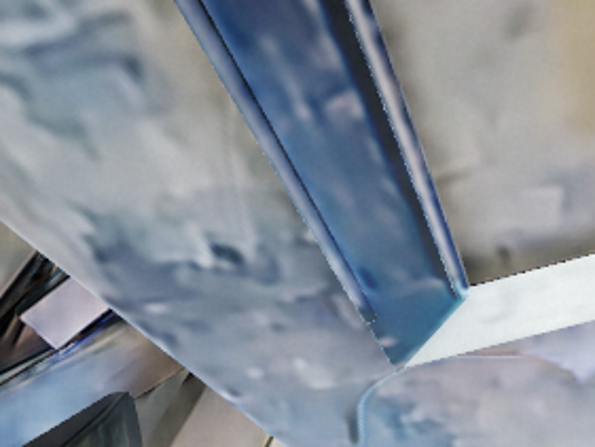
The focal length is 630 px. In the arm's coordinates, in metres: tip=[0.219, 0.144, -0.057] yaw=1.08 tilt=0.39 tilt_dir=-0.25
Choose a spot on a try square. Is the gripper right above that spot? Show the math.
Try square: pixel (303, 49)
Spot straight below the gripper: (376, 228)
Error right in the image ~ -0.010 m
Error up in the image ~ 0.042 m
Image right, in the arm's axes = (cos(yaw), sin(yaw)) = (cos(1.08), sin(1.08)) = (0.471, 0.882)
Image up, in the arm's axes = (-sin(yaw), cos(yaw)) = (-0.882, 0.471)
Move = error right * image right + error up * image up = -0.010 * (0.471, 0.882) + 0.042 * (-0.882, 0.471) = (-0.042, 0.011) m
Goal = tip + move = (0.219, 0.144) + (-0.042, 0.011) = (0.177, 0.155) m
Length of the move = sqrt((-0.042)**2 + 0.011**2) = 0.043 m
Lined up (within 0.02 m)? 0.043 >= 0.02, so no
